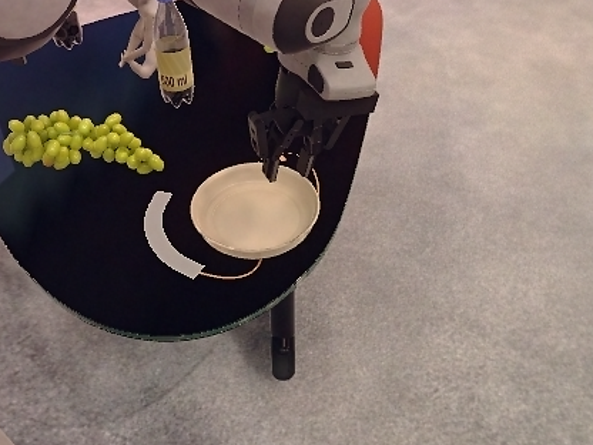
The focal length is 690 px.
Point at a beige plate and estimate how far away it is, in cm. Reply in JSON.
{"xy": [233, 206], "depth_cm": 109.5}
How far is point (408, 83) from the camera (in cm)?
205.8
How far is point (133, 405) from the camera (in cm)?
124.0
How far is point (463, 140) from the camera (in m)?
1.839
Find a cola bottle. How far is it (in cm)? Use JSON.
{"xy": [180, 60], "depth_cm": 124.9}
